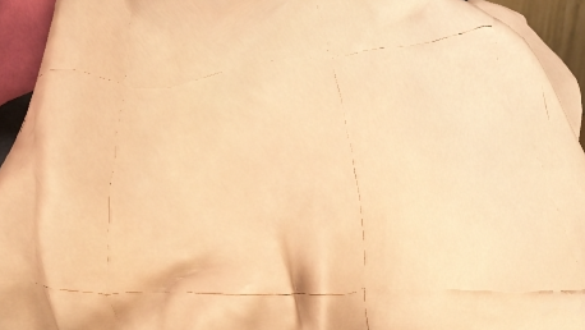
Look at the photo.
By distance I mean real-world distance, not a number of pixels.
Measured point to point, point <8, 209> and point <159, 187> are 0.05 m apart.
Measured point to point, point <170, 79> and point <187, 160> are 0.04 m apart.
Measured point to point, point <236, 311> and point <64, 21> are 0.12 m apart.
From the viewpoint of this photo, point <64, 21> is 0.20 m away.
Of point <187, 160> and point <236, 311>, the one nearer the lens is point <236, 311>.
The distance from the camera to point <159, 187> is 0.18 m.
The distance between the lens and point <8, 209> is 0.17 m.
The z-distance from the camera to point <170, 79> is 0.20 m.
